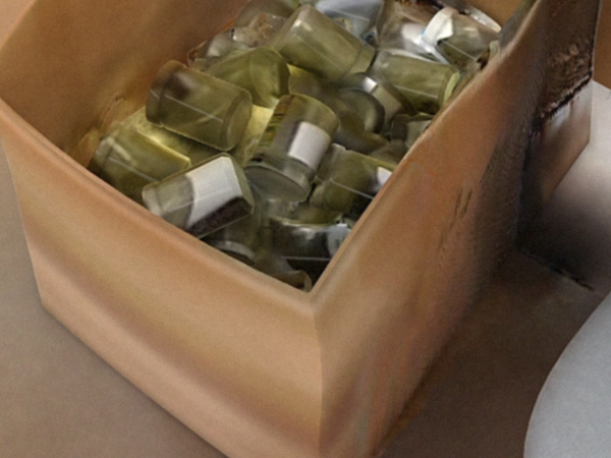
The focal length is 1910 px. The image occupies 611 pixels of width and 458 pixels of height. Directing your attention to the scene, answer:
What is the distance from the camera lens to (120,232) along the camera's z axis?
215.6 cm

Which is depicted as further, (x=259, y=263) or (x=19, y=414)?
(x=19, y=414)

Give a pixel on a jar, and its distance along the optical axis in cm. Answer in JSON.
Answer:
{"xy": [287, 174], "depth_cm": 236.9}

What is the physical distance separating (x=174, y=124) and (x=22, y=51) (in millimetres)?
271

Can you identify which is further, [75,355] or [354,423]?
[75,355]

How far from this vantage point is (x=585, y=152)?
268.0 cm

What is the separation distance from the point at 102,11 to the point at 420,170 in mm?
502

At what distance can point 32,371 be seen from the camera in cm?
258.6

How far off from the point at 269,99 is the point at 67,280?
347mm

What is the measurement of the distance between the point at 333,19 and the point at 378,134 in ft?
0.625

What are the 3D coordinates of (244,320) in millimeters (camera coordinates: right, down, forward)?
(-67, 100, 2109)

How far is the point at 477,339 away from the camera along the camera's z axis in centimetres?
254.5

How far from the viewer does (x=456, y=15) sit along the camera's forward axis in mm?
2599

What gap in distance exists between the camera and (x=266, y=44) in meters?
2.592

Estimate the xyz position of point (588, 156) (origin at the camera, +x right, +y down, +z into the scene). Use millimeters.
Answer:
(397, -102, 2676)

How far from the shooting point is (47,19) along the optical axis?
2260 millimetres

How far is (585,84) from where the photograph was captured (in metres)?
2.539
